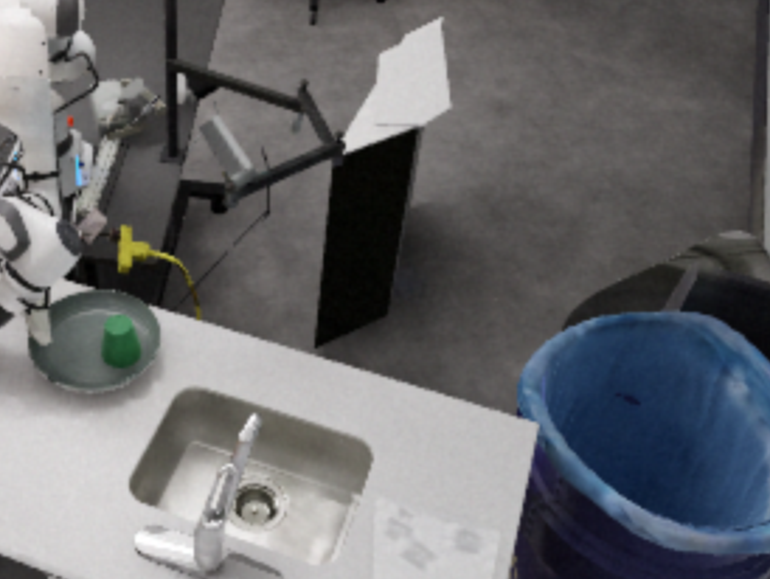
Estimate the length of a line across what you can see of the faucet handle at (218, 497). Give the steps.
True span ≈ 14.1 cm
Endpoints: (204, 556), (226, 464)
Apparent span = sqrt((226 - 204)^2 + (556 - 464)^2) = 95 px
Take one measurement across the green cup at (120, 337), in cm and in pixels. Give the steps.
True span ≈ 10.0 cm
Endpoints: (120, 314), (120, 368)
Apparent span = 368 - 314 = 54 px
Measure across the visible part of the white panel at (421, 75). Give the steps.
True span ≈ 19.6 cm
Endpoints: (376, 75), (446, 75)
Apparent span = 446 - 376 = 70 px
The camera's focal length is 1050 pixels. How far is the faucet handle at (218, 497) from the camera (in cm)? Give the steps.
Depth = focal length * true span / apparent span = 1050 * 14.1 / 95 = 155.8 cm
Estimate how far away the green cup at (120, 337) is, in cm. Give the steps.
Depth = focal length * true span / apparent span = 1050 * 10.0 / 54 = 194.4 cm
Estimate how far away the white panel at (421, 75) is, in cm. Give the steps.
Depth = focal length * true span / apparent span = 1050 * 19.6 / 70 = 294.0 cm
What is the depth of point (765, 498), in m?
2.036
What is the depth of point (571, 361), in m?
2.140
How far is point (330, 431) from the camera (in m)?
1.900
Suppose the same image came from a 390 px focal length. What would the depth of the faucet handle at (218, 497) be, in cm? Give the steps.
Depth = focal length * true span / apparent span = 390 * 14.1 / 95 = 57.9 cm
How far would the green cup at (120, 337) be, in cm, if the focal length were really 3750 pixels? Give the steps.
Depth = focal length * true span / apparent span = 3750 * 10.0 / 54 = 694.4 cm
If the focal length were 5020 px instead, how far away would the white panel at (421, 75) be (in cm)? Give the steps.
Depth = focal length * true span / apparent span = 5020 * 19.6 / 70 = 1405.6 cm
